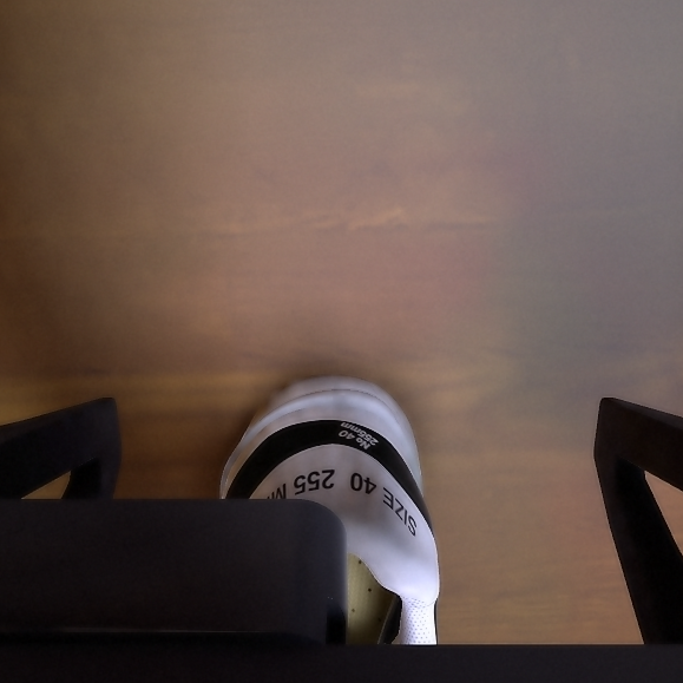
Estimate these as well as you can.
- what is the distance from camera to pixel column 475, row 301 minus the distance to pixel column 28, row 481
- 23.6 centimeters
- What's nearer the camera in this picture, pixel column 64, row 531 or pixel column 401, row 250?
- Pixel column 64, row 531
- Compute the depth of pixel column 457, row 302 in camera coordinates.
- 37.5 centimeters
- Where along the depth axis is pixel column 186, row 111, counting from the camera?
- 35.3 centimeters
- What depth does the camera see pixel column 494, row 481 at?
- 40.0 centimeters
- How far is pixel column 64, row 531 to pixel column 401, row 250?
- 28.0 centimeters
